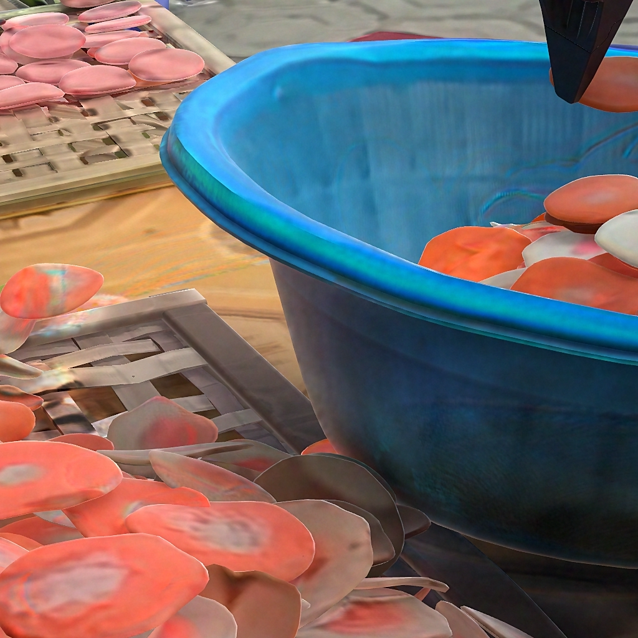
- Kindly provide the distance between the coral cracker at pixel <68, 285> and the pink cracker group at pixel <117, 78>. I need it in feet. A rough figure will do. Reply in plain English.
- It comes to 2 feet.
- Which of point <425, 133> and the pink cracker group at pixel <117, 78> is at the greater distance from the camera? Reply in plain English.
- It's the pink cracker group at pixel <117, 78>.
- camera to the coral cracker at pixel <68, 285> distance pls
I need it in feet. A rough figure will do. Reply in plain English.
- About 4 feet from the camera.
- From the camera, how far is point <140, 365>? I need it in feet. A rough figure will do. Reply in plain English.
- Point <140, 365> sits about 4 feet away.
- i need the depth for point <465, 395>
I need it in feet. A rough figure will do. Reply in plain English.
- About 3 feet.
